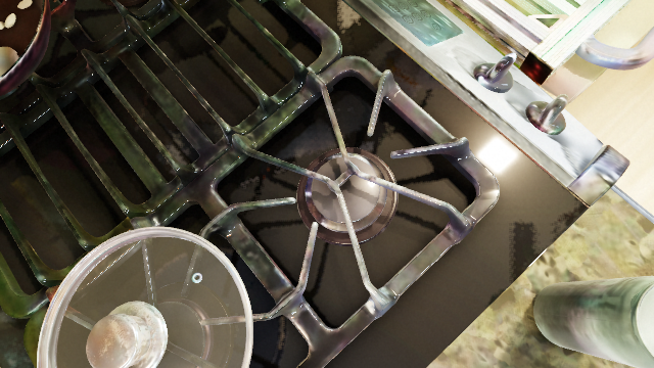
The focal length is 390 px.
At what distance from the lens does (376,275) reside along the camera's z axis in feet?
1.282

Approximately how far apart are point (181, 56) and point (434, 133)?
12.95 inches

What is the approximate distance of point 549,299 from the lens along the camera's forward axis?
0.335 meters

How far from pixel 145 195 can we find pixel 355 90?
0.882 ft

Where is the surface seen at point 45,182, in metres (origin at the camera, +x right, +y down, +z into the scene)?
(-0.291, -0.002, 0.404)

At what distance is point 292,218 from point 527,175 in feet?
0.813

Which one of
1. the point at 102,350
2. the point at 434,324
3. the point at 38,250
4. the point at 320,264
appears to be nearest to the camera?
the point at 102,350

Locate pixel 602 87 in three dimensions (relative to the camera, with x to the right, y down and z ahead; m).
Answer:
(0.960, -0.337, 1.360)

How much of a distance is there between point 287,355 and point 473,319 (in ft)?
0.595

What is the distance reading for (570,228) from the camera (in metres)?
0.384

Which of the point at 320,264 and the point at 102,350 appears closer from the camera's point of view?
the point at 102,350

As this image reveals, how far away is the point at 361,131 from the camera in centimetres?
43.7

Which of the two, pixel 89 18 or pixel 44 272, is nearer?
pixel 44 272

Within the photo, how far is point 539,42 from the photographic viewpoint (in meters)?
0.522

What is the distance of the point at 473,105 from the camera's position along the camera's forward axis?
16.87 inches

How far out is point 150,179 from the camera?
41.9 centimetres

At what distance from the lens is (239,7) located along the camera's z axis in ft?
1.434
